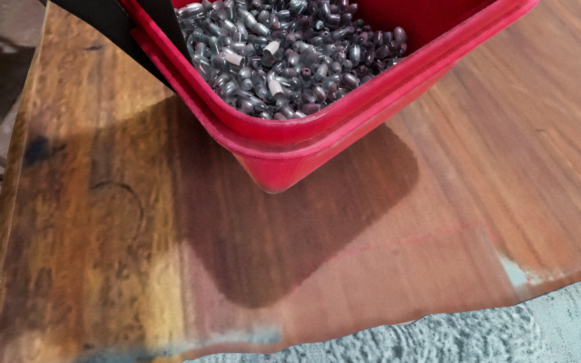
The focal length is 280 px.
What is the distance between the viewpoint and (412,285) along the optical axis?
0.125 meters

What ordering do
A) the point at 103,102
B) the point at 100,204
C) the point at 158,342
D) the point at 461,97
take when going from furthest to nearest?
the point at 461,97
the point at 103,102
the point at 100,204
the point at 158,342

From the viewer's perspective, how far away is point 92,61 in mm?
164

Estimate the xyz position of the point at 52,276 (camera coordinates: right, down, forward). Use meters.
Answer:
(-0.100, 0.040, 0.116)

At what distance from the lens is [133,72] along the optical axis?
0.163 metres

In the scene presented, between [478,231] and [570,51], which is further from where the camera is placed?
[570,51]

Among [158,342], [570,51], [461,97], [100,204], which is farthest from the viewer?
[570,51]

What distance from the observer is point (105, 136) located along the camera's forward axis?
5.68 inches

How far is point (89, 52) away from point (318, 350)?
0.204m

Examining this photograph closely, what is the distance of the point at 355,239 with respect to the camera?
0.431 feet

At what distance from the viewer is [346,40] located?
12.9 cm

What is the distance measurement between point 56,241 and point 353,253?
13.3cm

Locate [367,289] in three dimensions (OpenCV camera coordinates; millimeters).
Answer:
(34, 48, 123)

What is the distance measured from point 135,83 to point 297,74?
101 millimetres

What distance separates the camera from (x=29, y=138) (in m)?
0.141

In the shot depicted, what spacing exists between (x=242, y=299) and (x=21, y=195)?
0.115 meters

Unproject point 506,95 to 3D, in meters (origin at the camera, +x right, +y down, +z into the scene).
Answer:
(0.140, -0.056, 0.178)

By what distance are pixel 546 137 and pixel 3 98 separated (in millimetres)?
1500

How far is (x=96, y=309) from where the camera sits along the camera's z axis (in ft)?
0.367

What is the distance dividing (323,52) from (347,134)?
0.082 m

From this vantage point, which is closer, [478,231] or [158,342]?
[158,342]

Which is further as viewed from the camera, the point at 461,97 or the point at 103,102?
the point at 461,97

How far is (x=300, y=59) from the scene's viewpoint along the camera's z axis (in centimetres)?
12.6
